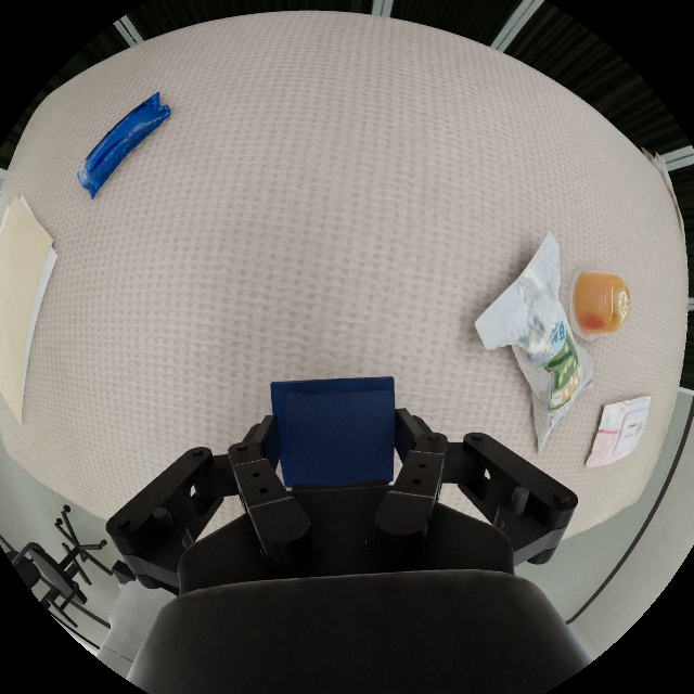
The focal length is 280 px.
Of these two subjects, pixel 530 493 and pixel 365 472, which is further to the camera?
pixel 365 472

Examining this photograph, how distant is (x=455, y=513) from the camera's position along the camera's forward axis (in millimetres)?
61

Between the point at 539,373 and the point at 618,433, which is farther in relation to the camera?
the point at 618,433

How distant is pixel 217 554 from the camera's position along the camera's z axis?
4.7cm

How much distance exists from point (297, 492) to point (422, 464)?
40 mm

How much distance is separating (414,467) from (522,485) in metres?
0.035

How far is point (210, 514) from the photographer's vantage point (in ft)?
0.281

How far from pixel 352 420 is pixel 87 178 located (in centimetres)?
35.7

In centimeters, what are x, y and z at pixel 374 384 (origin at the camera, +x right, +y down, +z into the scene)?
(1.4, 2.0, 14.2)

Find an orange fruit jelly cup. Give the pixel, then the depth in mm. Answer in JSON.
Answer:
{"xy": [595, 291], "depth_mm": 191}

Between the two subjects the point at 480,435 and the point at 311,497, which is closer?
the point at 311,497

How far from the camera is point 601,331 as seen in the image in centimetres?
20.0

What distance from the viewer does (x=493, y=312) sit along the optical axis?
7.44 inches

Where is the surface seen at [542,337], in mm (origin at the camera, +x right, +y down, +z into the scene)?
(157, -7, 182)

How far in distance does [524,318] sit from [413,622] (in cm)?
22.6

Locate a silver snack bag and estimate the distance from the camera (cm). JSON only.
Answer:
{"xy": [521, 305], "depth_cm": 19.1}

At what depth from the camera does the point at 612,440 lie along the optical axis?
230mm

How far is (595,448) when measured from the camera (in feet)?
0.791

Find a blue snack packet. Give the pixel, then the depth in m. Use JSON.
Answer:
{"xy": [101, 165], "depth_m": 0.156}

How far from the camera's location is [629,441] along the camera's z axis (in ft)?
0.752
